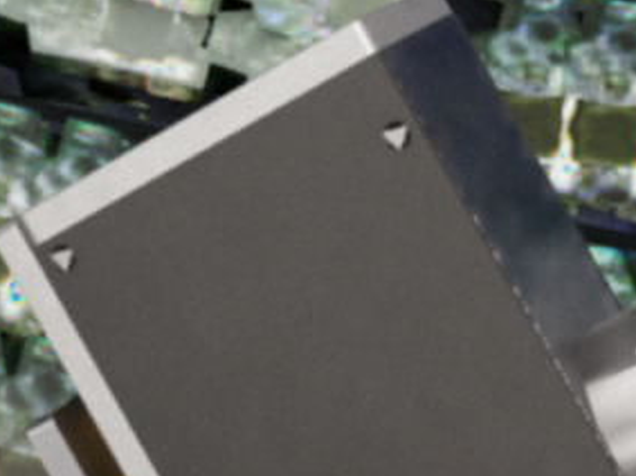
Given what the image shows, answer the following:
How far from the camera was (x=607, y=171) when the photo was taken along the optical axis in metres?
0.665

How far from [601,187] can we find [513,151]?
0.219m

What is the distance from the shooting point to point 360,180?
0.422 meters

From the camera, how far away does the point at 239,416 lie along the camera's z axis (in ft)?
1.439

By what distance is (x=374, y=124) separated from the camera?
0.419 metres

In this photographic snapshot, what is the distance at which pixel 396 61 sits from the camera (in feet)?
1.382

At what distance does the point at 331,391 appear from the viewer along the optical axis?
17.00 inches

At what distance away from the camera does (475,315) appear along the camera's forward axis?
0.421 metres

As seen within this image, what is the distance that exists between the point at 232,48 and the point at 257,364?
0.227 meters

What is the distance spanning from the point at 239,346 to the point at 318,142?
3.8 centimetres

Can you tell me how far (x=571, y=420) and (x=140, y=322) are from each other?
7.4 cm

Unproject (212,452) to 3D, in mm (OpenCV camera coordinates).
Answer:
(-17, 36, 442)

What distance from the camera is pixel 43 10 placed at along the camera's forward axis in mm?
646

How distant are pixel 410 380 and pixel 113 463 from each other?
0.212 feet

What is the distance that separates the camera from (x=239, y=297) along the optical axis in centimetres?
43.4

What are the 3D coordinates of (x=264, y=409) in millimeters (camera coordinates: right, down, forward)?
(-9, 28, 437)

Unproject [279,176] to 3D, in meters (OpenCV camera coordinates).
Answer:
(-0.006, -0.010, 0.426)

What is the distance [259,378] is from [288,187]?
0.033 m
